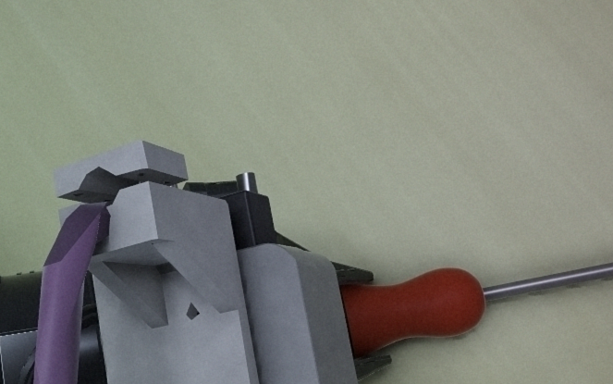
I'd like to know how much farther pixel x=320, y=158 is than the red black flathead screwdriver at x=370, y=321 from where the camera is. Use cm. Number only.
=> 4.5
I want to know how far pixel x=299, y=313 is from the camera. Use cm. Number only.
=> 15.6
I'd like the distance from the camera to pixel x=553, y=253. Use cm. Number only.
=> 32.8
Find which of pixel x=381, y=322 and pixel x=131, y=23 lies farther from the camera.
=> pixel x=131, y=23
